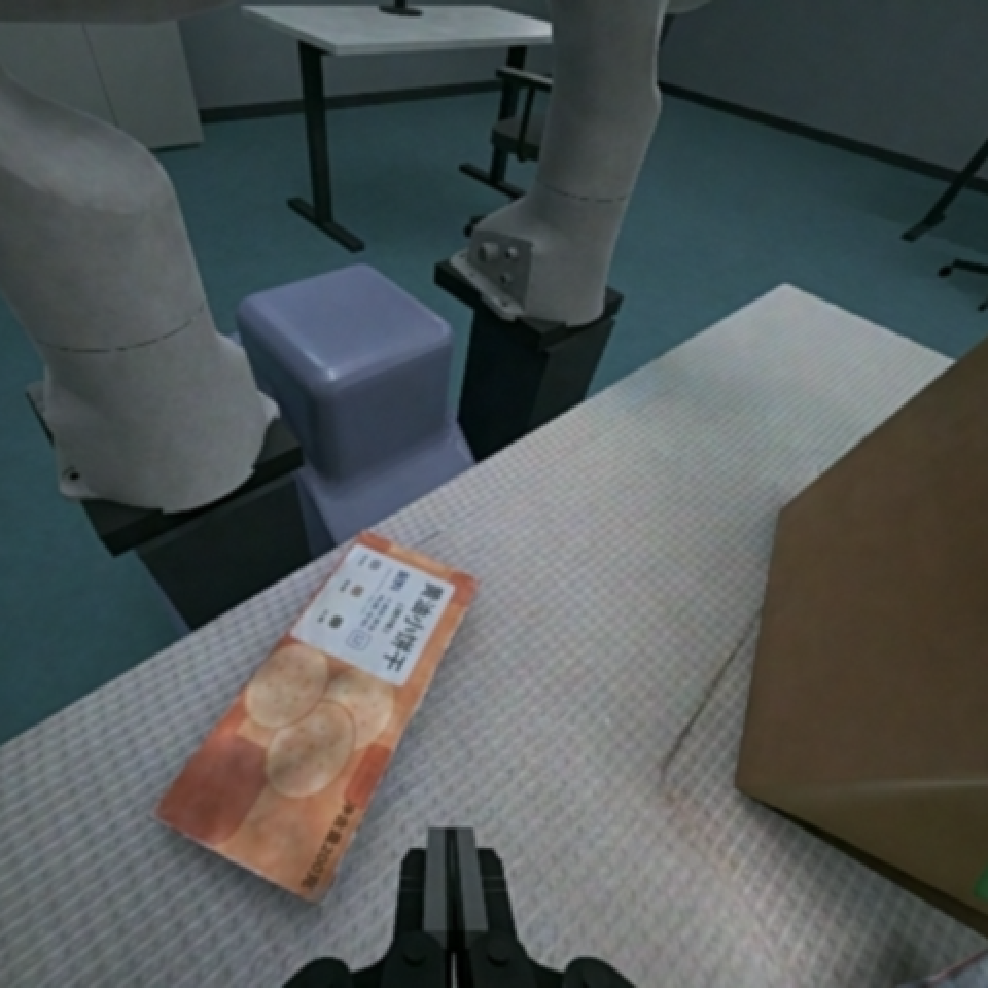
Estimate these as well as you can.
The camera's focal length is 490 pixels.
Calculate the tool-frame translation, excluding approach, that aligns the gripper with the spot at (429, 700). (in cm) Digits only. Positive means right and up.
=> (-0.8, -3.3)
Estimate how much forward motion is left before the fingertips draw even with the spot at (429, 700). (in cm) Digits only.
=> 20.1
